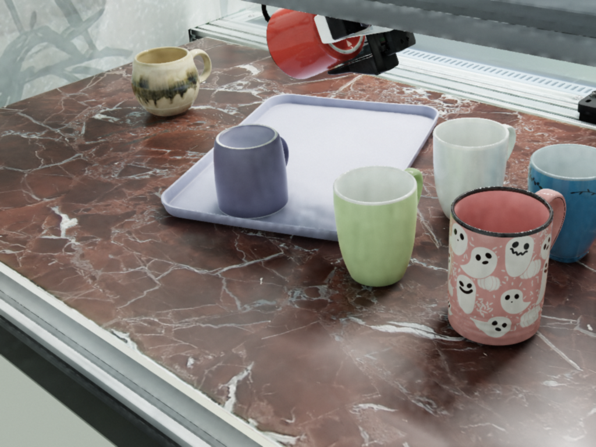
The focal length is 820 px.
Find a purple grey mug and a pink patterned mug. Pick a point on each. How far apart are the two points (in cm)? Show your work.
Purple grey mug: at (254, 181), depth ≈ 93.9 cm
Pink patterned mug: at (508, 287), depth ≈ 70.0 cm
Difference across the image ≈ 25.1 cm
Depth difference = 93.9 − 70.0 = 23.9 cm
Distance = √(difference across the image² + depth difference²) = √(25.1² + 23.9²) = 34.7 cm
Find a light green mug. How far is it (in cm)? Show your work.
Pixel: (375, 197)
Edges: (370, 286), (379, 165)
Apparent size = √((379 − 370)² + (286 − 165)²) = 121 px
Real size ≈ 12.3 cm
Depth = focal length × real size / apparent size = 820 × 12.3 / 121 = 83.4 cm
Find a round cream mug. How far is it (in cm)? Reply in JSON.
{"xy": [156, 71], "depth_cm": 120.8}
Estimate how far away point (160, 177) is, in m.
1.081
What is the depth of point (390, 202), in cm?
76.8
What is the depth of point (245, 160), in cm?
92.8
